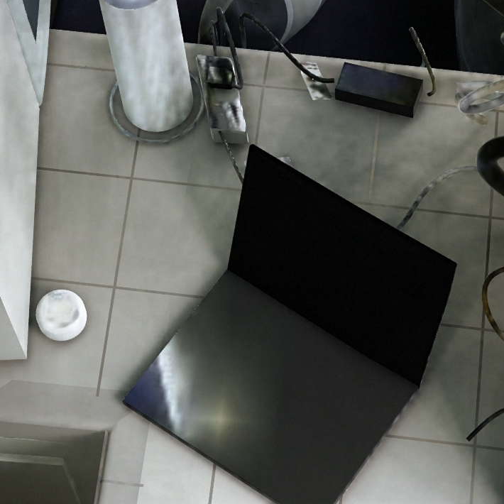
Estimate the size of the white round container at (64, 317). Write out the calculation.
Physical span ≈ 6.2 cm
Edge pixels: (52, 291), (70, 339)
Span in pixels = √((70 - 52)² + (339 - 291)²) = 51 px
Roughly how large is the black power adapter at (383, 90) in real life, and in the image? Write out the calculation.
Physical span ≈ 10.8 cm
Edge pixels: (337, 80), (419, 99)
Span in pixels = √((419 - 337)² + (99 - 80)²) = 84 px
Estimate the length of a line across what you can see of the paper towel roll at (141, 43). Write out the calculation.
Physical span ≈ 8.9 cm
Edge pixels: (110, 49), (182, 36)
Span in pixels = √((182 - 110)² + (49 - 36)²) = 73 px
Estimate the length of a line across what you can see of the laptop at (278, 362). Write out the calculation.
Physical span ≈ 35.5 cm
Edge pixels: (218, 466), (366, 212)
Span in pixels = √((366 - 218)² + (466 - 212)²) = 294 px
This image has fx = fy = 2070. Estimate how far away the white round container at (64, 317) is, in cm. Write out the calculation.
Distance = focal length × physical span / span in pixels = 2070 × 6.2 / 51 = 251.6 cm
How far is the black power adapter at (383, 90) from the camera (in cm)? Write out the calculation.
Distance = focal length × physical span / span in pixels = 2070 × 10.8 / 84 = 266.1 cm
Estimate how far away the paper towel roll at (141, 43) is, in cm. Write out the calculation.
Distance = focal length × physical span / span in pixels = 2070 × 8.9 / 73 = 252.4 cm
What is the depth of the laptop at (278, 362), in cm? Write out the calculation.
Distance = focal length × physical span / span in pixels = 2070 × 35.5 / 294 = 249.9 cm
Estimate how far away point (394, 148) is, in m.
2.650
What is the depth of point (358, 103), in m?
2.676
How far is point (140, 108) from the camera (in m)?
2.623
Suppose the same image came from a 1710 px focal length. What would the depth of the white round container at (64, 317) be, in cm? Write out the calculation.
Distance = focal length × physical span / span in pixels = 1710 × 6.2 / 51 = 207.9 cm
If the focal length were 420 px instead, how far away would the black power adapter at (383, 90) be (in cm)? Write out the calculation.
Distance = focal length × physical span / span in pixels = 420 × 10.8 / 84 = 54.0 cm
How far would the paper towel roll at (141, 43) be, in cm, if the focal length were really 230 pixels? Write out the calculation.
Distance = focal length × physical span / span in pixels = 230 × 8.9 / 73 = 28.0 cm
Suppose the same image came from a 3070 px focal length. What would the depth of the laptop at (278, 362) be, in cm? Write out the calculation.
Distance = focal length × physical span / span in pixels = 3070 × 35.5 / 294 = 370.7 cm
